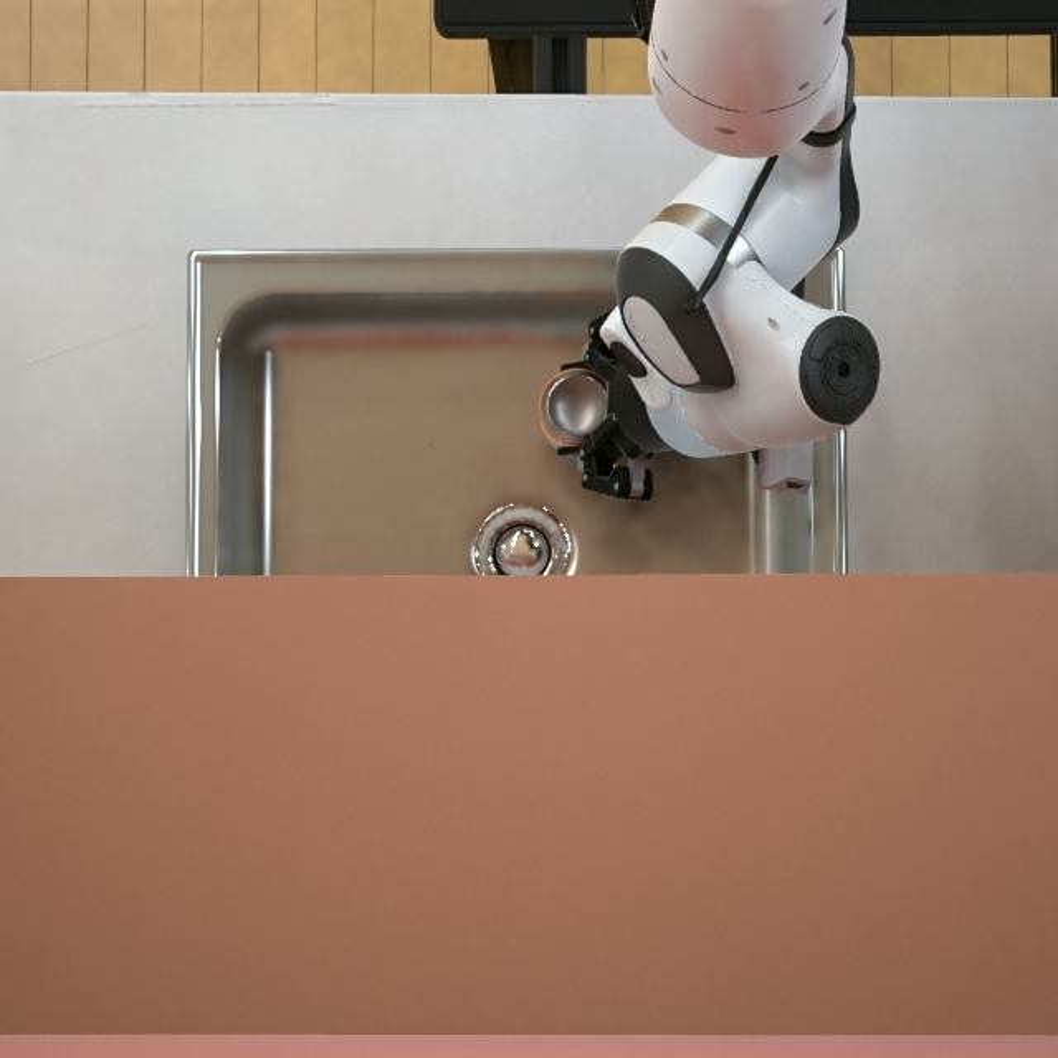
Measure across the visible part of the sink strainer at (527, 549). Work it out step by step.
Physical size: about 4.5 cm
Edge pixels: (492, 549), (551, 549)
Size in pixels = 551 - 492 = 59 px
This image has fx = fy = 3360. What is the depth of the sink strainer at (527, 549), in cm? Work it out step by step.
Distance = focal length * physical size / size in pixels = 3360 * 4.5 / 59 = 256.3 cm
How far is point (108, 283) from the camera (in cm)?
245.6
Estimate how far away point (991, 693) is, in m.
1.478
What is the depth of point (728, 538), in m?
2.541
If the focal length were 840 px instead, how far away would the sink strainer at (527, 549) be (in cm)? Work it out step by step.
Distance = focal length * physical size / size in pixels = 840 * 4.5 / 59 = 64.1 cm
